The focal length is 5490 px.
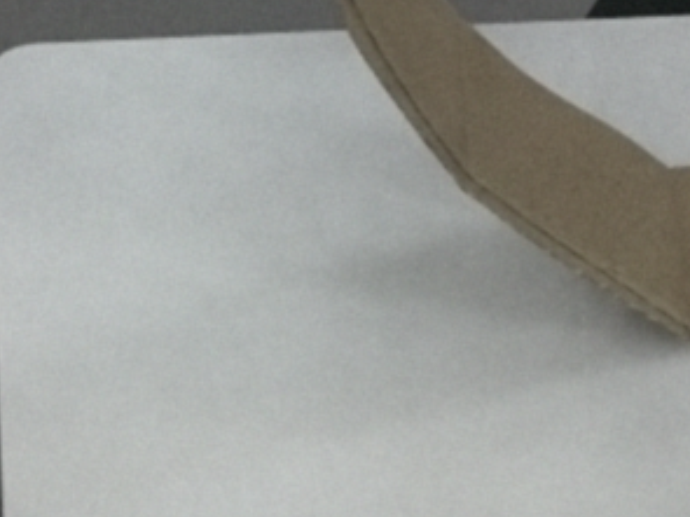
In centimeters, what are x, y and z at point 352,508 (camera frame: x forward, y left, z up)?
(337.1, -0.4, -15.4)

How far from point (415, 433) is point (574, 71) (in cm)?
39.9

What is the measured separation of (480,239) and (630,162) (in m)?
0.110

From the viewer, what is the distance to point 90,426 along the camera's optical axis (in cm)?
343.1

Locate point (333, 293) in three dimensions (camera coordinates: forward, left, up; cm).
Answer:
(353.7, 0.8, -2.3)

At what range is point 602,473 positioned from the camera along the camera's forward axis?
3397 mm

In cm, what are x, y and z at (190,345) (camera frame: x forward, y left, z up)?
(349.5, 9.8, -5.5)

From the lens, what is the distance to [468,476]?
3.395 m

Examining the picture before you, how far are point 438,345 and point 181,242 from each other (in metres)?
0.197

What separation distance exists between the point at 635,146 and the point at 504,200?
19.6 cm

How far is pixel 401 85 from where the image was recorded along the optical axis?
132.33 inches

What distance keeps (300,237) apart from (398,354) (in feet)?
0.447

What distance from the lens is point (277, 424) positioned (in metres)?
3.434

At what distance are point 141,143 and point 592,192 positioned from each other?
333 mm

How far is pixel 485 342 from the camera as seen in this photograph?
3498 millimetres

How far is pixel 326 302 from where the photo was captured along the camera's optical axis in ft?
11.580

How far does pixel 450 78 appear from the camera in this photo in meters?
3.448

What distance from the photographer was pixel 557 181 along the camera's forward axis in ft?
11.446
